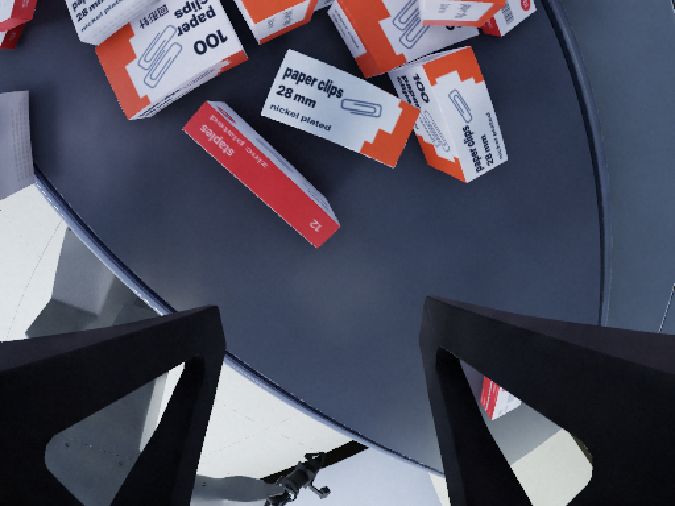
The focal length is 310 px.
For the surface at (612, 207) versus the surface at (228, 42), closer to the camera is the surface at (228, 42).
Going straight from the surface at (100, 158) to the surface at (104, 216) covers 1.2 inches.
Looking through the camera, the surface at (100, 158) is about 4.5 inches away.
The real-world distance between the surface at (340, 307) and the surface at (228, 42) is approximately 5.8 inches.
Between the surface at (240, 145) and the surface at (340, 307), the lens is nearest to the surface at (240, 145).
